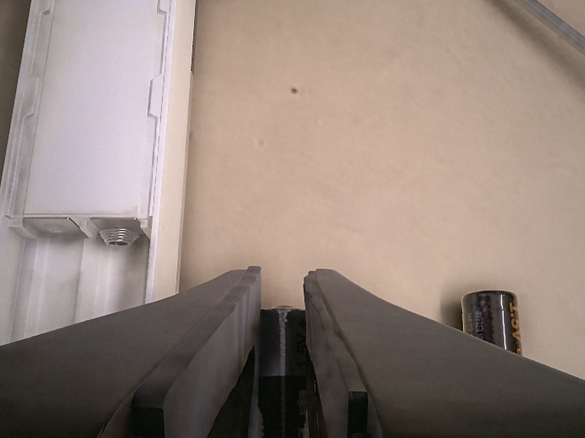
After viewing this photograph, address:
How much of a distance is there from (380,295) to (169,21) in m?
0.067

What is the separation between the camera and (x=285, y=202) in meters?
0.139

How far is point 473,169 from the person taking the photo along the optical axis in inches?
5.53

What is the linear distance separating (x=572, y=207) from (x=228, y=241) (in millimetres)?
71

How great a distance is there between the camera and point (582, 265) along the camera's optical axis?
0.133m

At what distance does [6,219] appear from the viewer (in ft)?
0.383

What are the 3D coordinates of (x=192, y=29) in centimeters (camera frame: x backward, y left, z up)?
(-14.5, 2.2, 4.1)

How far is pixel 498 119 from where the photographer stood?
0.144m

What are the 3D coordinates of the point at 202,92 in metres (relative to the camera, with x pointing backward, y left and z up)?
(-0.147, 0.020, 0.028)

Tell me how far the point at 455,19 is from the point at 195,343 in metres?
0.121

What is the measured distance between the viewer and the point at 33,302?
0.394 feet

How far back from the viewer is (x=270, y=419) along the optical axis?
0.348 ft

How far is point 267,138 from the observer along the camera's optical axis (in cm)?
14.3

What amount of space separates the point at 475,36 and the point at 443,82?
1.4 cm

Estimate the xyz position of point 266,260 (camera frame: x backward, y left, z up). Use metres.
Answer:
(-0.135, 0.005, -0.008)

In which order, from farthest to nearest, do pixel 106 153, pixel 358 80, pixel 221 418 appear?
pixel 358 80
pixel 106 153
pixel 221 418

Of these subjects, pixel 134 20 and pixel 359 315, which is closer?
pixel 359 315

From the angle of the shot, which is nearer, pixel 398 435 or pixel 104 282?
pixel 398 435

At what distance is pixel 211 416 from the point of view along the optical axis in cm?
6.1

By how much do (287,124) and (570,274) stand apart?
6.6cm

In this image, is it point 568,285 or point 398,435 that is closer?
point 398,435

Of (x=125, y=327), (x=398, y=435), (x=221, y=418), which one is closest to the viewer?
(x=398, y=435)

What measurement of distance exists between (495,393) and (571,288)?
3.95 inches
